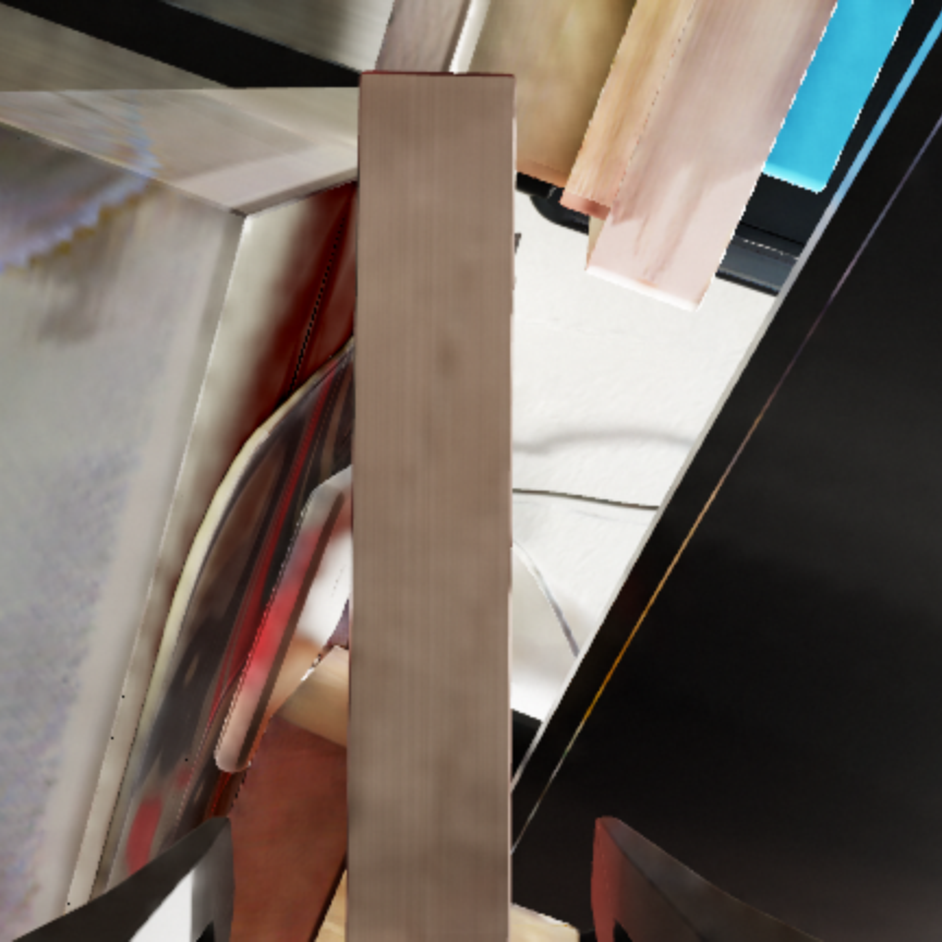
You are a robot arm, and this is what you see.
The spot at (419,559): how far in front of the fingers, along the direction the hand points? Report lengths in centimetres.
Answer: ~0.6 centimetres
From the camera's perspective on the wrist, up or down to point at the spot at (753,97)?
Answer: Up
How far is the spot at (186,561) from where the fingertips are? Report lengths in centimetres.
Answer: ~5.6 centimetres
Is the closest approach of the TCP's axis to the spot at (419,559) within 3 centimetres? Reply YES or NO.
Answer: NO
Check whether the spot at (753,97) lies right of the TCP. Reply YES or NO.
Answer: YES
If we only count the gripper's forward direction, how far is the spot at (753,97) from the fingertips? Report lengths in centimetres.
Answer: ~7.5 centimetres
